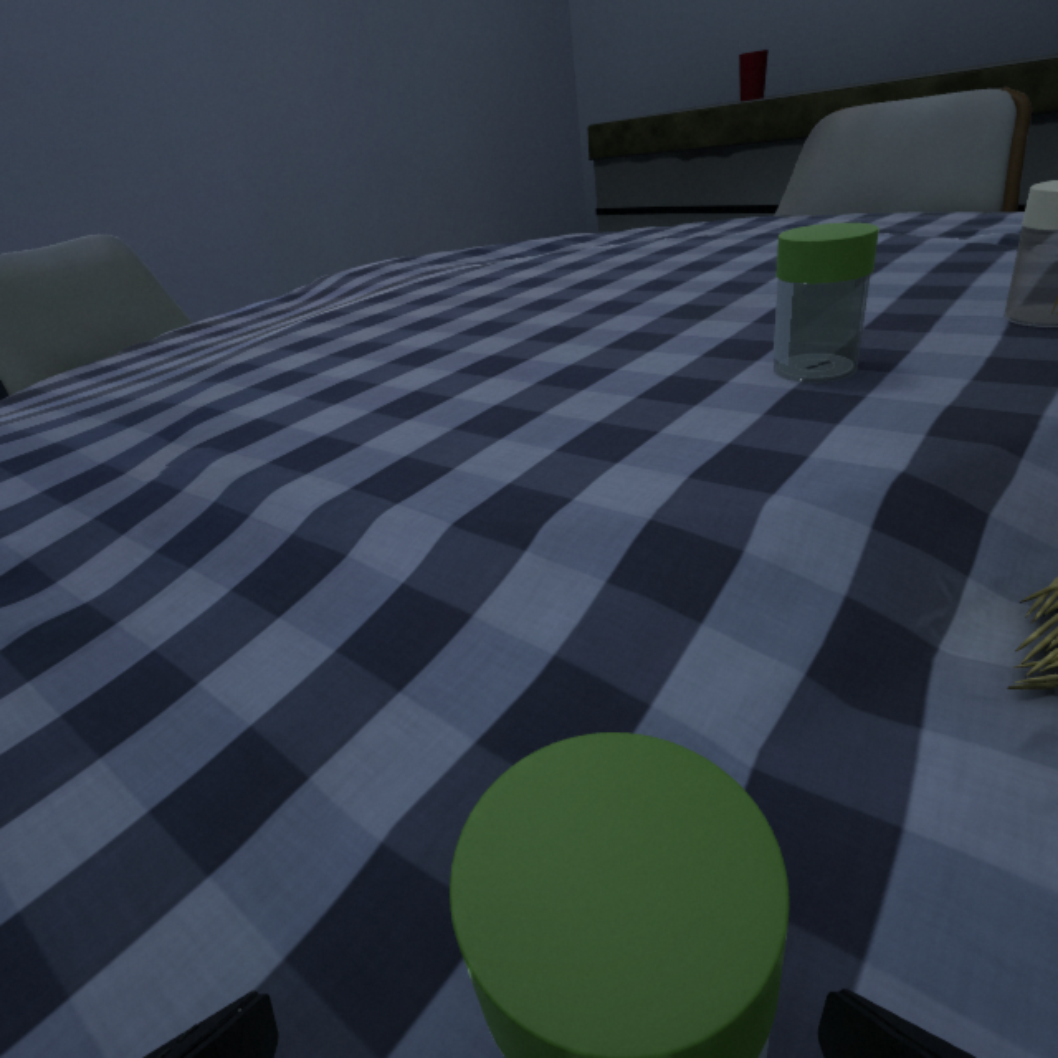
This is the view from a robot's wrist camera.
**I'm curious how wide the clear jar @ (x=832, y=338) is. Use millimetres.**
roughly 47 mm

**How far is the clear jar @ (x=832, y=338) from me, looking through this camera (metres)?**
roughly 0.368 m

